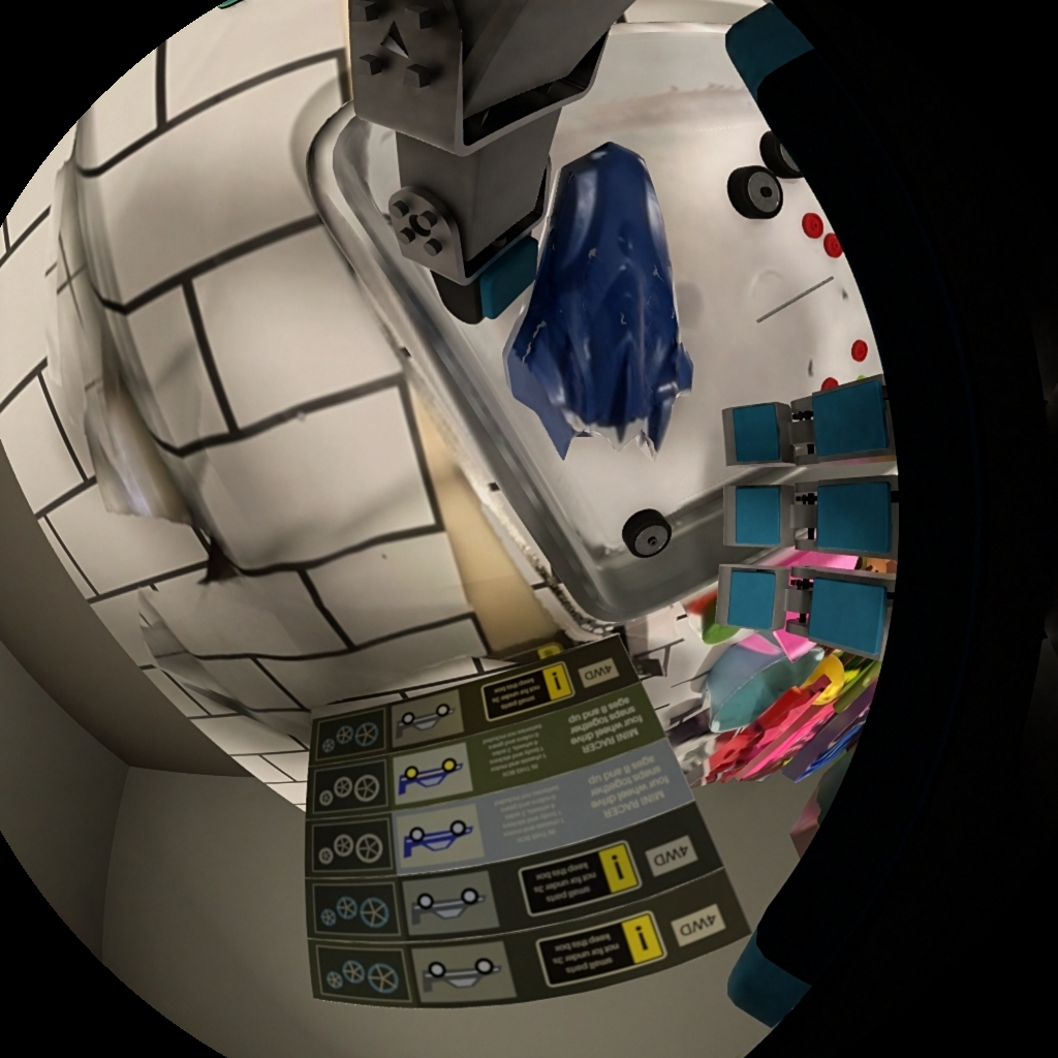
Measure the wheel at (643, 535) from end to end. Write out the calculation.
Physical size ~ 2.4 cm
Endpoints: (628, 548), (665, 518)
Apparent size = sqrt((665 - 628)**2 + (548 - 518)**2) = 48 px
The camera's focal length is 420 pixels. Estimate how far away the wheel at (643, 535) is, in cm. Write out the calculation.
Distance = focal length * physical size / apparent size = 420 * 2.4 / 48 = 21.0 cm
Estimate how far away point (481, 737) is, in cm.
22.8
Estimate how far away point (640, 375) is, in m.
0.146
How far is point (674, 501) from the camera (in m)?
0.209
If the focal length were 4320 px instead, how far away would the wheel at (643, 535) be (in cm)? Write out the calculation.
Distance = focal length * physical size / apparent size = 4320 * 2.4 / 48 = 216.0 cm
